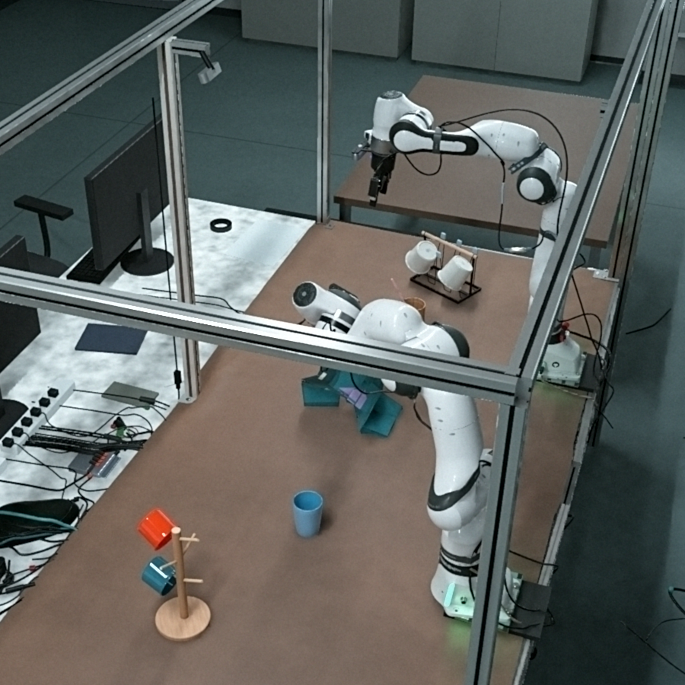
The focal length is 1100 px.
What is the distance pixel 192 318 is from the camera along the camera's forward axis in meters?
1.665

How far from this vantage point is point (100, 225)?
371.1 cm

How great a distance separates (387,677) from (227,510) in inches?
27.30

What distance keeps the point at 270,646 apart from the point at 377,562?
38.5 centimetres

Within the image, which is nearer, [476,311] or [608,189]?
[476,311]

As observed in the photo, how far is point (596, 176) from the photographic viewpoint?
208.8 cm

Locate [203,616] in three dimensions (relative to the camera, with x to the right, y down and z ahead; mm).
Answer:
(-338, 669, 2676)

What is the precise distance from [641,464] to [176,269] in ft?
7.067

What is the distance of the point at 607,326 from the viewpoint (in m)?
3.806

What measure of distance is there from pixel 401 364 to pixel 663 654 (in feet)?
7.932

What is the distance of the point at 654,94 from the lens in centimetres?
359.6

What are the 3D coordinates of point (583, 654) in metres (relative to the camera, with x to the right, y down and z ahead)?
(0.781, 1.014, 3.571)

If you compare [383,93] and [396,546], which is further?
[383,93]

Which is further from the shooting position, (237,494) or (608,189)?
(608,189)

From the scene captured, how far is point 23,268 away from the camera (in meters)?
3.300

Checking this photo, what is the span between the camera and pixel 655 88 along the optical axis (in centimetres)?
358.5

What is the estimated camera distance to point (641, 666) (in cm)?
353.7
